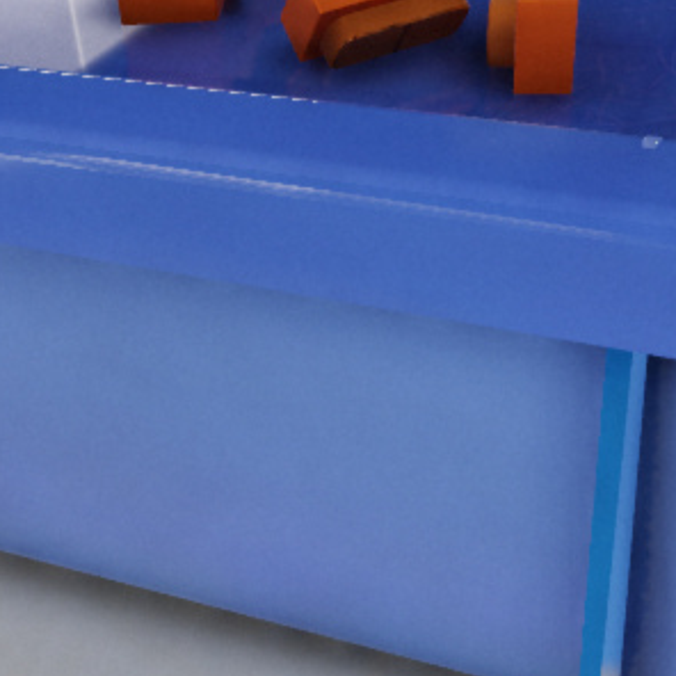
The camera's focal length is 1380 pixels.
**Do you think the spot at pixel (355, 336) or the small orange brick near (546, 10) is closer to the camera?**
the spot at pixel (355, 336)

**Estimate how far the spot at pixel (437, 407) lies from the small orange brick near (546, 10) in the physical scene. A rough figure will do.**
13cm

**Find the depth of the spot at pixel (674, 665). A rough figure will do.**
13cm

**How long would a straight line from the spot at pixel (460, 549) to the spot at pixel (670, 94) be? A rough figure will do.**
13cm

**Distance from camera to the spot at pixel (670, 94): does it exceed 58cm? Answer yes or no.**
no

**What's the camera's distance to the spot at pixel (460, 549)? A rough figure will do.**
13cm

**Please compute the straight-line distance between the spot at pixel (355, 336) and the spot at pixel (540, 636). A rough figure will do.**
4cm

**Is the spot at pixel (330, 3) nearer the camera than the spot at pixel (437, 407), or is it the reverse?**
the spot at pixel (437, 407)

